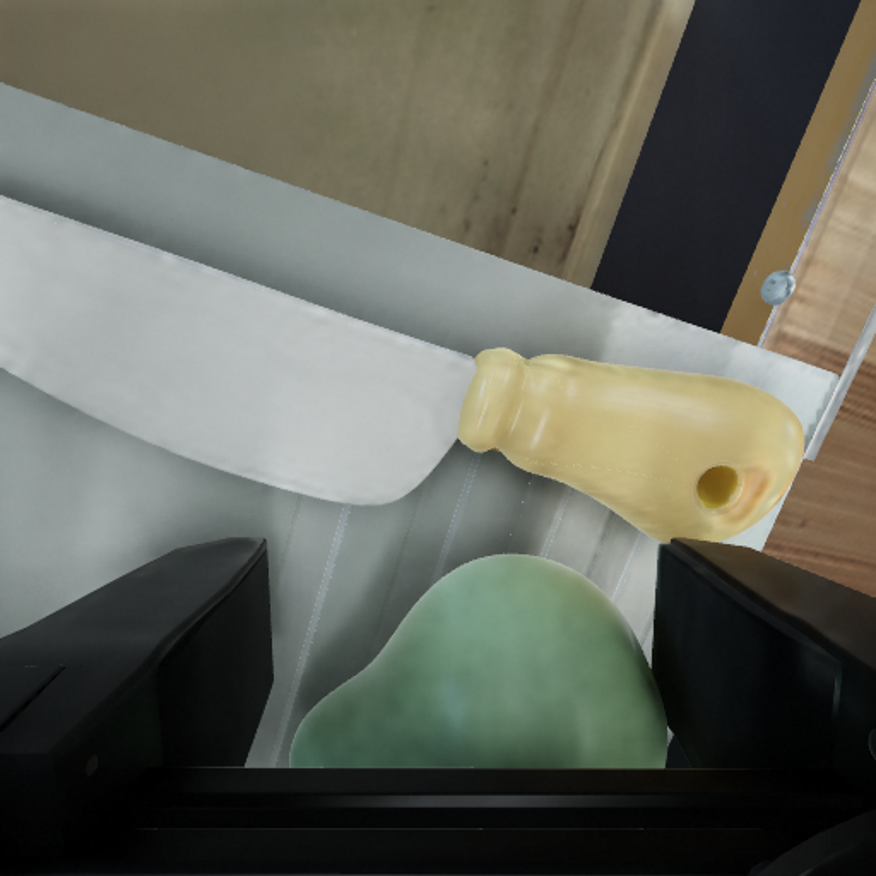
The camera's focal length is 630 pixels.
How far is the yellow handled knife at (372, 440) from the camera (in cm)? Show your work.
Physical size ≈ 2.5 cm
Edges: (356, 504), (399, 333)
Size in the image = √((399 - 356)² + (504 - 333)²) = 176 px
Distance from the camera = focal length · physical size / size in the image = 630 · 2.5 / 176 = 8.9 cm
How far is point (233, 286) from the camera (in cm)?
7.2
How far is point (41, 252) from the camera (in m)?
0.067
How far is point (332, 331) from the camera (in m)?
0.077
